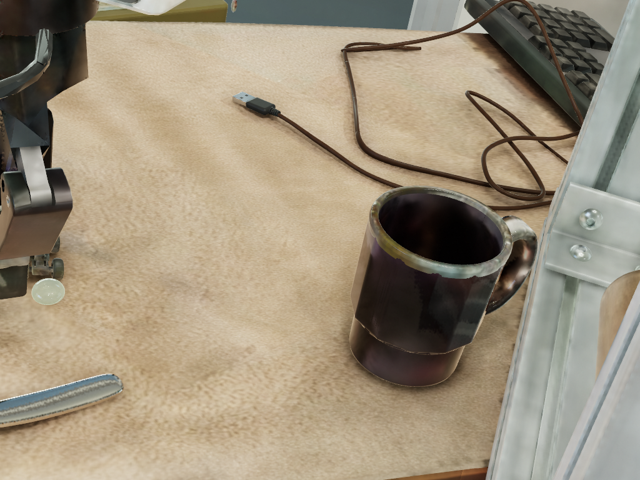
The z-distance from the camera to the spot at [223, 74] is thirty-five inches.
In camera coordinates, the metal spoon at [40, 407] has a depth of twenty-two inches.
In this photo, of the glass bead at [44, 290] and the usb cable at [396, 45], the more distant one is the usb cable.
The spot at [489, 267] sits twenty-three inches from the camera.
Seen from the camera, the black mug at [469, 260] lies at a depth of twenty-five inches.
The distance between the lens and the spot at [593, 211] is twenty-seven inches.
